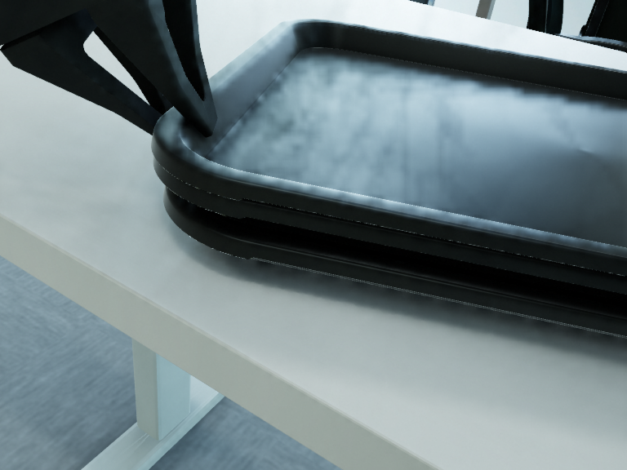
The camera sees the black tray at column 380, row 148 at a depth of 11.1 inches.
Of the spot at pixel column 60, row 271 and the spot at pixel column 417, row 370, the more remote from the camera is the spot at pixel column 60, row 271.
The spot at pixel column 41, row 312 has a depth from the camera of 47.8 inches.
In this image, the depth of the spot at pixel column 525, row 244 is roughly 7.3 inches.
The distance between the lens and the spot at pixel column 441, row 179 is 10.3 inches.
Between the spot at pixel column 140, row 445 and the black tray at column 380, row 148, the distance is 32.7 inches.
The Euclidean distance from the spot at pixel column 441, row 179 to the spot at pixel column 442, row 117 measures 3.5 inches.
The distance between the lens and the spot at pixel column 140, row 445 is 36.9 inches.
